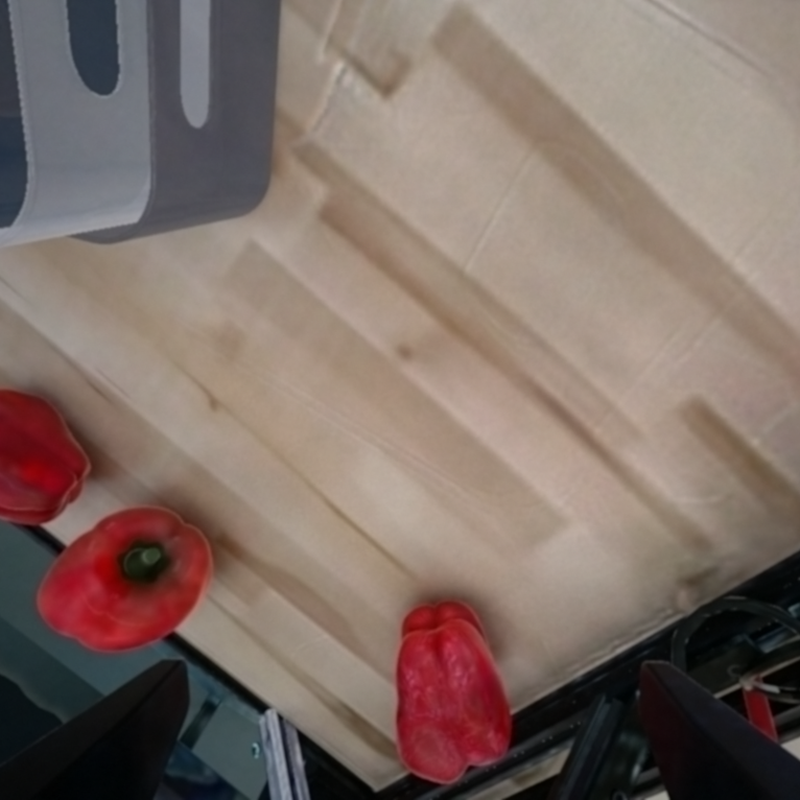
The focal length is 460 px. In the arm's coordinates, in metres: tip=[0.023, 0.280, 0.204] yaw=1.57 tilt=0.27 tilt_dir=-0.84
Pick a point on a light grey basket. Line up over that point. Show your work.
Light grey basket: pixel (74, 194)
Where the gripper would land: (487, 394)
Error right in the image ≈ -0.100 m
Error up in the image ≈ 0.086 m
Image right, in the arm's axes = (cos(yaw), sin(yaw)) = (cos(1.57), sin(1.57)) = (0.001, 1.000)
Image up, in the arm's axes = (-sin(yaw), cos(yaw)) = (-1.000, 0.001)
Move = error right × image right + error up × image up = -0.100 × (0.001, 1.000) + 0.086 × (-1.000, 0.001) = (-0.086, -0.100) m
Goal = tip + move = (0.023, 0.280) + (-0.086, -0.100) = (-0.063, 0.180) m
Length of the move = √((-0.086)² + (-0.100)²) = 0.132 m
Already lined up (within 0.02 m)? 0.132 ≥ 0.02, so no
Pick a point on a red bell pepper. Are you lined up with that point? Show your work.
Red bell pepper: pixel (453, 692)
Where the gripper would land: (487, 394)
Error right in the image ≈ -0.006 m
Error up in the image ≈ -0.139 m
Image right, in the arm's axes = (cos(yaw), sin(yaw)) = (cos(1.57), sin(1.57)) = (0.001, 1.000)
Image up, in the arm's axes = (-sin(yaw), cos(yaw)) = (-1.000, 0.001)
Move = error right × image right + error up × image up = -0.006 × (0.001, 1.000) + (-0.139) × (-1.000, 0.001) = (0.139, -0.006) m
Goal = tip + move = (0.023, 0.280) + (0.139, -0.006) = (0.162, 0.274) m
Length of the move = √(0.139² + (-0.006)²) = 0.139 m
Lined up (within 0.02 m)? 0.139 ≥ 0.02, so no
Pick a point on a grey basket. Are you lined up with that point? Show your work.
Grey basket: pixel (198, 191)
Where the gripper would land: (487, 394)
Error right in the image ≈ -0.100 m
Error up in the image ≈ 0.090 m
Image right, in the arm's axes = (cos(yaw), sin(yaw)) = (cos(1.57), sin(1.57)) = (0.001, 1.000)
Image up, in the arm's axes = (-sin(yaw), cos(yaw)) = (-1.000, 0.001)
Move = error right × image right + error up × image up = -0.100 × (0.001, 1.000) + 0.090 × (-1.000, 0.001) = (-0.090, -0.100) m
Goal = tip + move = (0.023, 0.280) + (-0.090, -0.100) = (-0.067, 0.180) m
Length of the move = √((-0.090)² + (-0.100)²) = 0.135 m
Lined up (within 0.02 m)? 0.135 ≥ 0.02, so no
